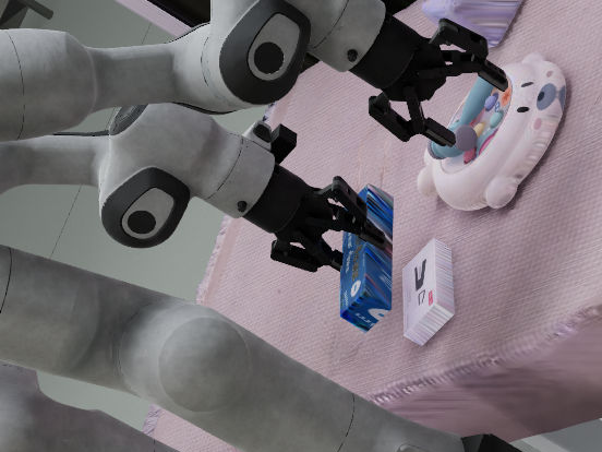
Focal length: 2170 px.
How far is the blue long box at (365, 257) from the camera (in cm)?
270.1
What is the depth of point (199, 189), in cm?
248.2
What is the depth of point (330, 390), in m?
2.251
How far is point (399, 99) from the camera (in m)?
2.354
